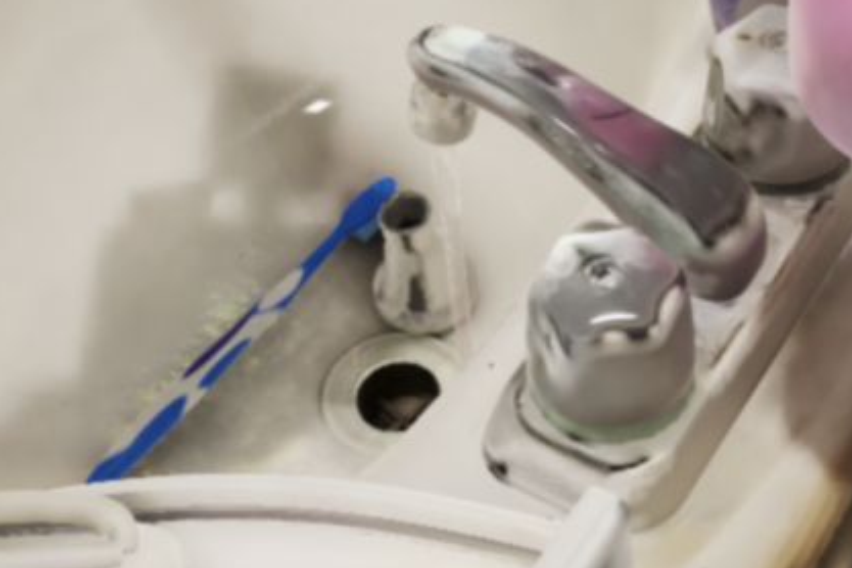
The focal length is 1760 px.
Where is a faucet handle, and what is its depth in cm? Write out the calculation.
Pixel: (609, 313)
Endpoints: (610, 231), (610, 427)
Apparent size = 427 − 231 = 196 px
Actual size ≈ 5.2 cm
Depth = focal length × actual size ÷ apparent size = 1760 × 5.2 ÷ 196 = 46.7 cm
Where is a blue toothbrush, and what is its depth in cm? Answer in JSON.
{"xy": [221, 354], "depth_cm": 68.6}
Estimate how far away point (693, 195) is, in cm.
49.4
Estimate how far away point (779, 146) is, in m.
0.52
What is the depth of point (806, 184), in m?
0.53
